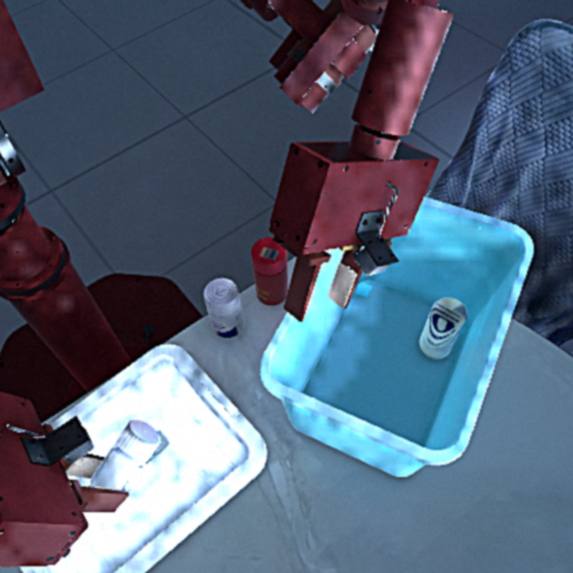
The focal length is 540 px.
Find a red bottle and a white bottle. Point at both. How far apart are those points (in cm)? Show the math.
Red bottle: at (265, 287), depth ≈ 75.4 cm
White bottle: at (137, 434), depth ≈ 47.8 cm
Gap across the image ≈ 19.2 cm
Depth gap = 75.4 - 47.8 = 27.6 cm
Distance = √(gap across the image² + depth gap²) = √(19.2² + 27.6²) = 33.6 cm
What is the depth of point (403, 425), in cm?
69.1
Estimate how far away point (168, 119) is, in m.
2.159
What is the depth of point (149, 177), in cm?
200.6
